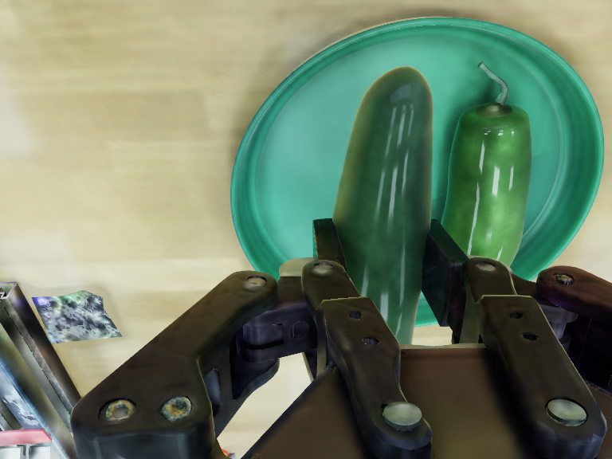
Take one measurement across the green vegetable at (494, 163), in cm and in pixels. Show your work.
Actual size: about 3.6 cm
Opposite edges: (450, 157), (531, 169)
Size in the image = sqrt((531 - 450)^2 + (169 - 157)^2) = 82 px
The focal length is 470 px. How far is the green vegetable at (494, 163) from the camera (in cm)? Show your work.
Distance = focal length * actual size / size in the image = 470 * 3.6 / 82 = 20.6 cm
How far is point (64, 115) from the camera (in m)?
0.231
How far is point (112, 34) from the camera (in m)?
0.209
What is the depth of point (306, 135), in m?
0.237
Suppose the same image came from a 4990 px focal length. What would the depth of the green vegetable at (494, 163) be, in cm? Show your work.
Distance = focal length * actual size / size in the image = 4990 * 3.6 / 82 = 219.1 cm
